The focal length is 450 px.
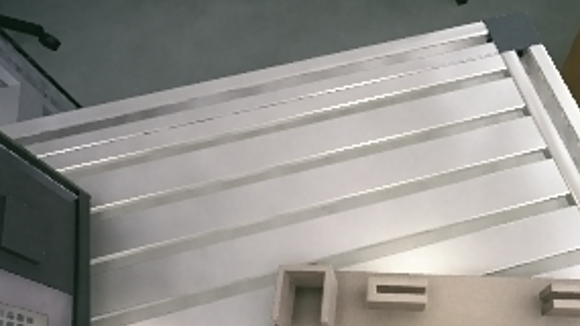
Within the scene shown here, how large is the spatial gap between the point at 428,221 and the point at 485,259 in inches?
1.84

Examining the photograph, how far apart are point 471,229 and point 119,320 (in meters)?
0.25

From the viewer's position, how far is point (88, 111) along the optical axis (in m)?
0.41

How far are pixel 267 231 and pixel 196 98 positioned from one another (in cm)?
13.9

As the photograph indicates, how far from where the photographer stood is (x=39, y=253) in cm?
28.1

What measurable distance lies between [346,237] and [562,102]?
20.3 centimetres

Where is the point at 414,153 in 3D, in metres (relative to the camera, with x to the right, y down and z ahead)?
(0.098, -0.007, 0.330)

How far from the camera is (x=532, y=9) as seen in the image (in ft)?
4.61

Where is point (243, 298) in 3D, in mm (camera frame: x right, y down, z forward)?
(-26, 90, 302)

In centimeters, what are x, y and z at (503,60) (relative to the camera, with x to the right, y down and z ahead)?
(18.3, -8.7, 35.8)

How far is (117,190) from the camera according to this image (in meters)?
0.36

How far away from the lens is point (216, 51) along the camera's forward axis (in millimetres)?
1583

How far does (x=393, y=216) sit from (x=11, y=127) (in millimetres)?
314

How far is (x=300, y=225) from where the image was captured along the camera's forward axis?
12.60 inches

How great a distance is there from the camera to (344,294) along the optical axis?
28.3 cm

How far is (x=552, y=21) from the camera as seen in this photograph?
136.3cm

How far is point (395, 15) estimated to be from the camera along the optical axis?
4.953 ft
